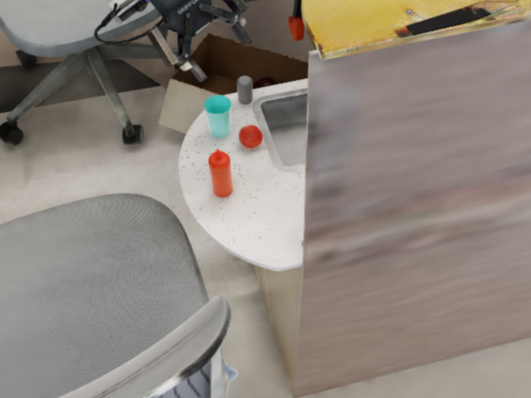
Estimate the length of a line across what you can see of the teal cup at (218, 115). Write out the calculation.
Real span ≈ 7.7 cm
Edge pixels: (218, 94), (218, 137)
Span in pixels = 137 − 94 = 43 px
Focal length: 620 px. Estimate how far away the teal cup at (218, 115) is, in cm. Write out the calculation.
Depth = focal length × real span / span in pixels = 620 × 7.7 / 43 = 111.0 cm
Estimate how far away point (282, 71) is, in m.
1.889
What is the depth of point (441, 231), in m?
0.946
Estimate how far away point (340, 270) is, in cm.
96.4
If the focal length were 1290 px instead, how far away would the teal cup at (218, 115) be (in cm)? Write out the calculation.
Depth = focal length × real span / span in pixels = 1290 × 7.7 / 43 = 231.0 cm
